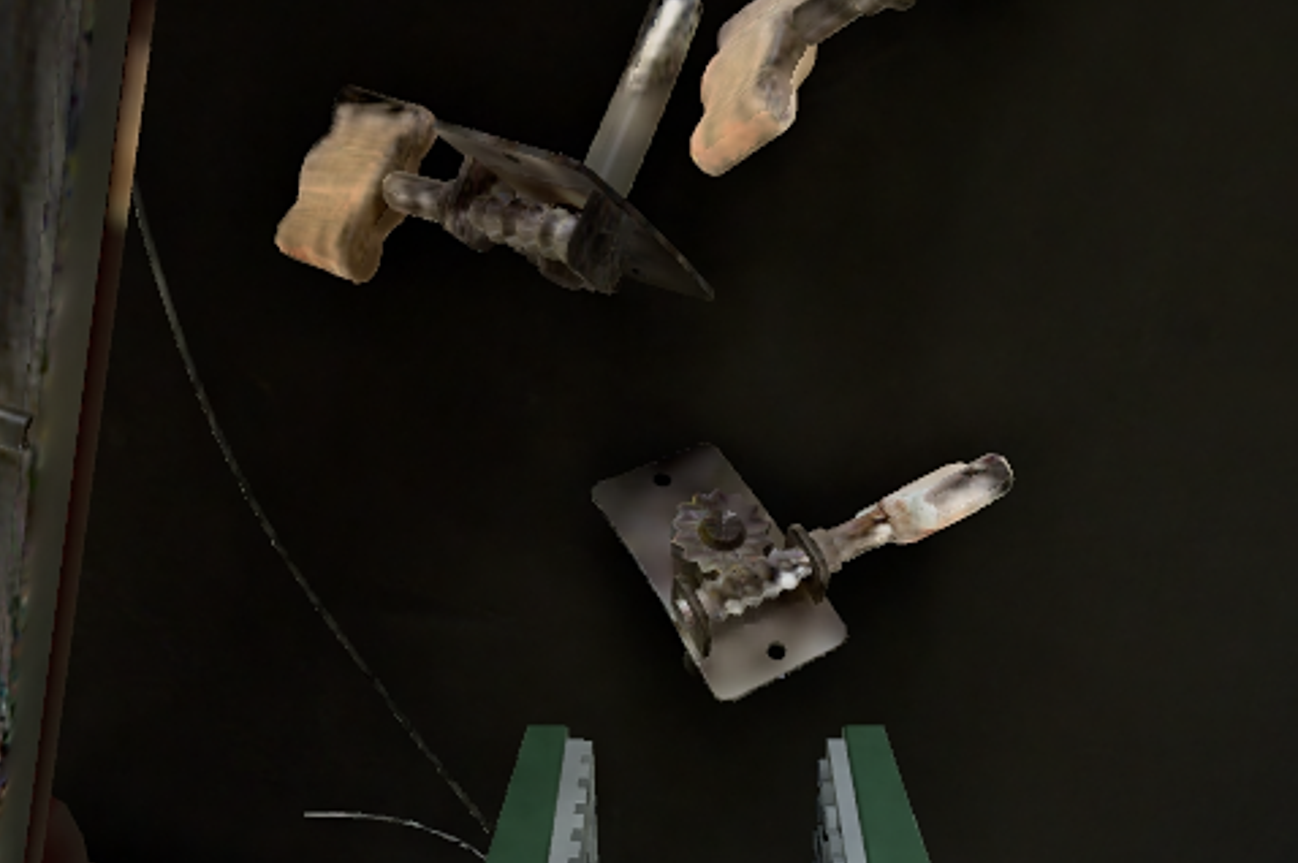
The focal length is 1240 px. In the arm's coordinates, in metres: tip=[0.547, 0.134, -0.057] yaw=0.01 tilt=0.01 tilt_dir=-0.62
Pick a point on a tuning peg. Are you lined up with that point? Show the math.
Tuning peg: at (707, 546)
Where the gripper would land: (701, 649)
Error right in the picture ~ 0.000 m
Error up in the picture ~ 0.026 m
Picture right, in the arm's axes = (cos(yaw), sin(yaw)) = (cos(0.01), sin(0.01)) = (1.000, 0.010)
Picture up, in the arm's axes = (-sin(yaw), cos(yaw)) = (-0.010, 1.000)
Move = error right * picture right + error up * picture up = 0.000 * (1.000, 0.010) + 0.026 * (-0.010, 1.000) = (0.000, 0.026) m
Goal = tip + move = (0.547, 0.134) + (0.000, 0.026) = (0.547, 0.160) m
Length of the move = sqrt(0.000**2 + 0.026**2) = 0.026 m
Lined up (within 0.02 m)? 0.026 >= 0.02, so no
